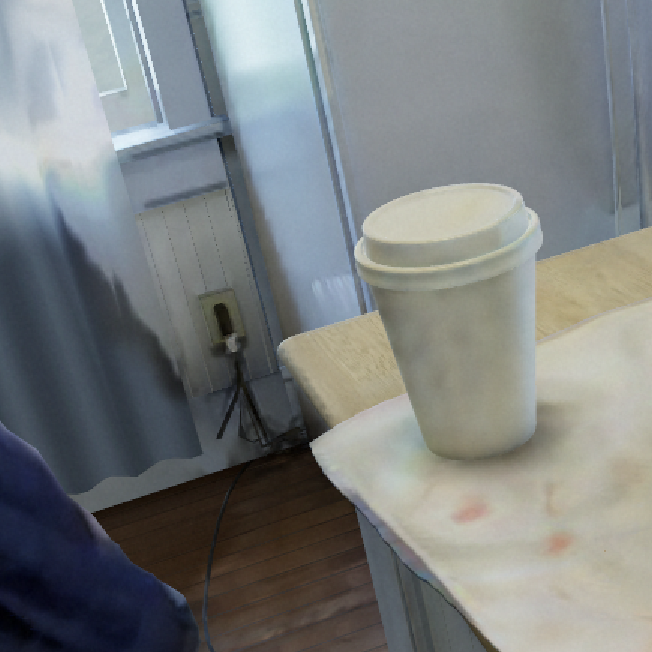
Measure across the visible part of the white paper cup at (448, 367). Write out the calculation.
True span ≈ 6.6 cm
Edge pixels: (402, 376), (534, 352)
Apparent span = sqrt((534 - 402)^2 + (376 - 352)^2) = 134 px
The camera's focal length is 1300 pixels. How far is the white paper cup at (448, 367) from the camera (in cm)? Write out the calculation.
Distance = focal length * true span / apparent span = 1300 * 6.6 / 134 = 64.0 cm
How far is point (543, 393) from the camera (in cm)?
69.7
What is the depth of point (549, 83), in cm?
170.8
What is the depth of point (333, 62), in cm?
161.4
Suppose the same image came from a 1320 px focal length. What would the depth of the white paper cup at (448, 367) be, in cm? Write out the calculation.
Distance = focal length * true span / apparent span = 1320 * 6.6 / 134 = 65.0 cm
